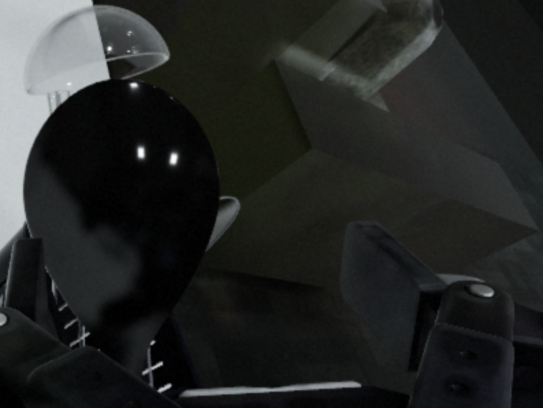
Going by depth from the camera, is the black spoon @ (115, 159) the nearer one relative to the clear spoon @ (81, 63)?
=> Yes.
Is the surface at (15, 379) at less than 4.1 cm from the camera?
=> No.
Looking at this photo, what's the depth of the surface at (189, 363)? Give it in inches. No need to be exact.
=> 10
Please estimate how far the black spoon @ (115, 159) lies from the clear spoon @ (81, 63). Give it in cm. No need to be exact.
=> 5
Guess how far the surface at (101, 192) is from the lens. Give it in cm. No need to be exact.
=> 17
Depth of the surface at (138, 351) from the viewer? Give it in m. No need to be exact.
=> 0.20
